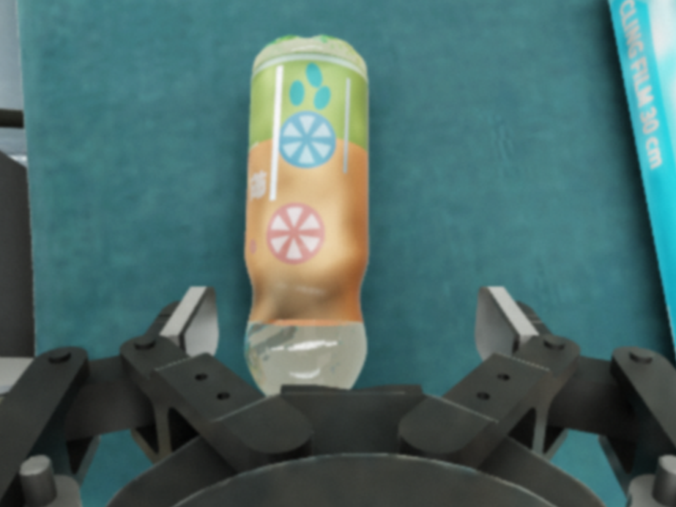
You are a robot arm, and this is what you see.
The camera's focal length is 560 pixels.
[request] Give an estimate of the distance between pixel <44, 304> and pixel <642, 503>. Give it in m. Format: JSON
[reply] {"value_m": 0.298}
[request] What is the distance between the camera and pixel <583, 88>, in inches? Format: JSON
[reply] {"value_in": 12.9}
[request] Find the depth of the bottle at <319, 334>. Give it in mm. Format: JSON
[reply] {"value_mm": 243}
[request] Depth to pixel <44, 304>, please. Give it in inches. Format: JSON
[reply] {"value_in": 12.0}
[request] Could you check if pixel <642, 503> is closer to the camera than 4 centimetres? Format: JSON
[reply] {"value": false}
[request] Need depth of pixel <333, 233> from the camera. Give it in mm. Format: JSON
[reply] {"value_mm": 251}
